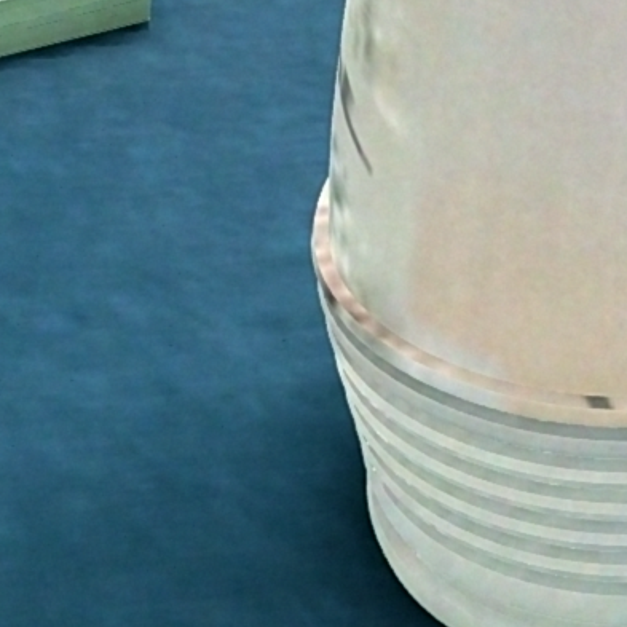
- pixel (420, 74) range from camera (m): 0.446
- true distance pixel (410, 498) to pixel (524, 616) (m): 0.020
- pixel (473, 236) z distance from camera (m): 0.450
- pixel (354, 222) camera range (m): 0.464
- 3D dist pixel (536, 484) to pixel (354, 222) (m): 0.038
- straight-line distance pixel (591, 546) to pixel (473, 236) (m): 0.042
